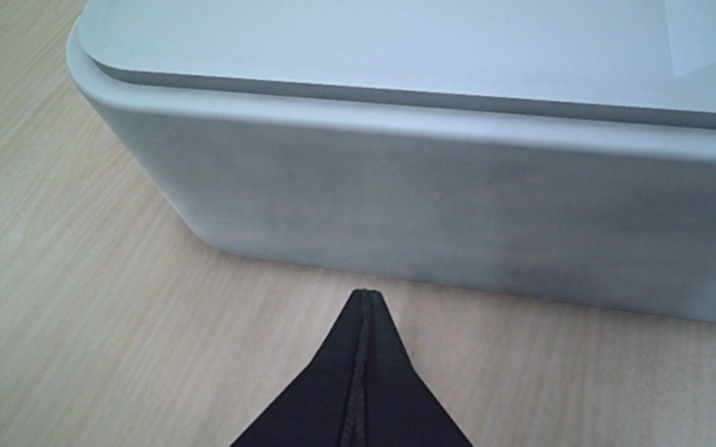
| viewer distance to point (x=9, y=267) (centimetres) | 16.3 |
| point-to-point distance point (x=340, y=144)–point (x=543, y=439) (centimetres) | 10.6 |
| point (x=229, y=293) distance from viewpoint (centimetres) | 15.0 |
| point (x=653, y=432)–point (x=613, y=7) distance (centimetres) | 11.8 |
